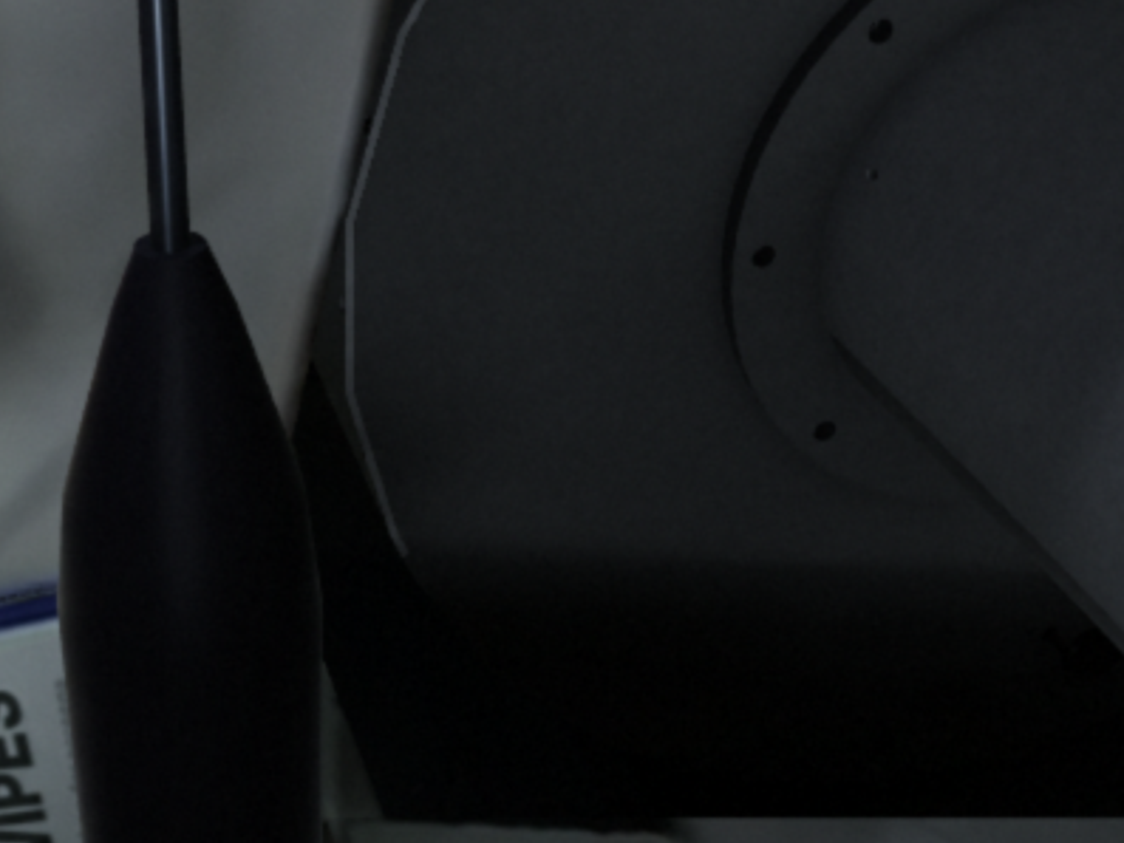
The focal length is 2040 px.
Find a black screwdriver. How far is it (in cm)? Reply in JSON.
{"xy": [182, 533], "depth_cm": 10.2}
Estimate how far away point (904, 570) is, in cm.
84.0
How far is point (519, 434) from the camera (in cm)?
75.8
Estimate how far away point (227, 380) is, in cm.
10.1
